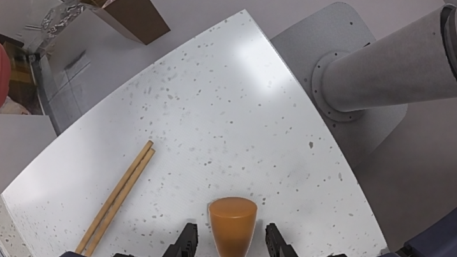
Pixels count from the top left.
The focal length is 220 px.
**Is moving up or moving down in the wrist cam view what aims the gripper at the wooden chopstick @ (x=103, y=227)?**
Down.

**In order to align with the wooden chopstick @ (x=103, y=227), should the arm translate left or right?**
Left.

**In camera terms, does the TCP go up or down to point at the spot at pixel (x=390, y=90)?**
Up.

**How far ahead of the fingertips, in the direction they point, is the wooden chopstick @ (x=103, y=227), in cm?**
1.7cm.

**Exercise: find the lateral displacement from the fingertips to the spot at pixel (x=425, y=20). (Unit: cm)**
Right: 32.8cm.

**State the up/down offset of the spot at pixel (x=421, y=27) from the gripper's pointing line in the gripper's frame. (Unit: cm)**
Up: 22.8cm.

